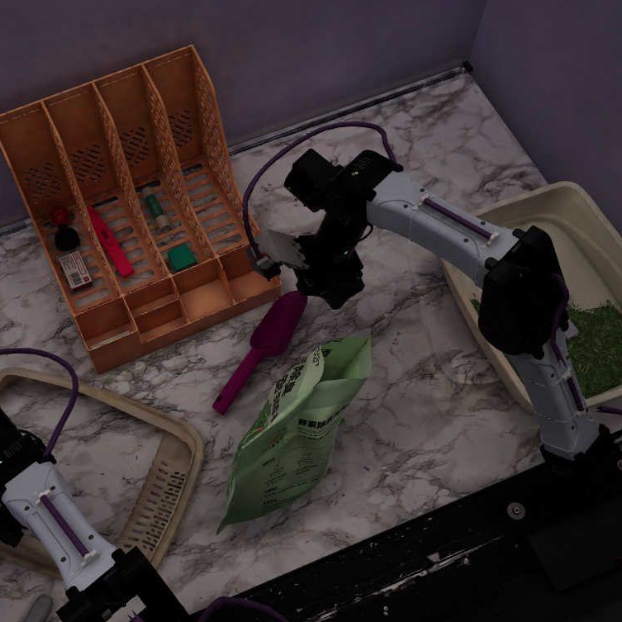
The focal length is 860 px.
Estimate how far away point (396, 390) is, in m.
1.34
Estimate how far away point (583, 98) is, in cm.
137.9
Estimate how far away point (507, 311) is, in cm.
96.1
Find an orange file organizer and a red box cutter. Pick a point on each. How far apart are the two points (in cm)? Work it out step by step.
Orange file organizer: at (190, 313), depth ≈ 138.9 cm
Red box cutter: at (123, 263), depth ≈ 144.3 cm
Difference across the image ≈ 14.2 cm
Depth difference = 144.3 − 138.9 = 5.4 cm
Distance = √(difference across the image² + depth difference²) = √(14.2² + 5.4²) = 15.2 cm
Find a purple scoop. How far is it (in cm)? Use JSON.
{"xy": [276, 337], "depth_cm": 138.2}
